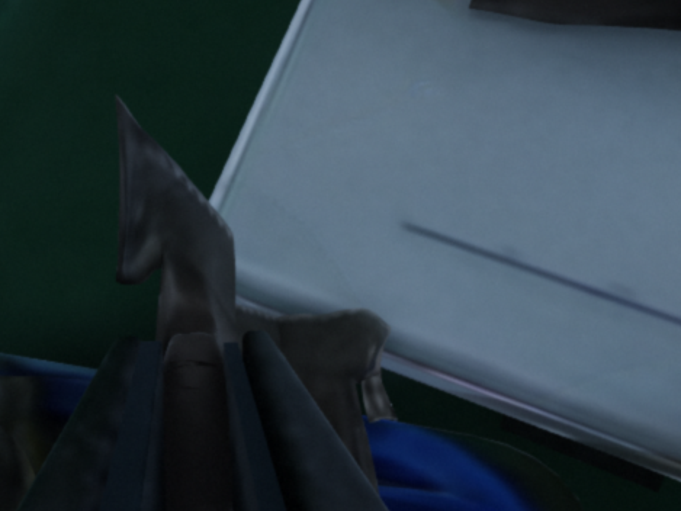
> Compute the norm of the vector from the point at (376, 395) to the point at (262, 369). (in millimetres)
Roughly 176 millimetres
> Give me the depth of the point at (372, 413). (in millimetres)
Roughly 227 millimetres
> Camera distance of the point at (41, 368)? (in millimetres)
Roughly 227 millimetres
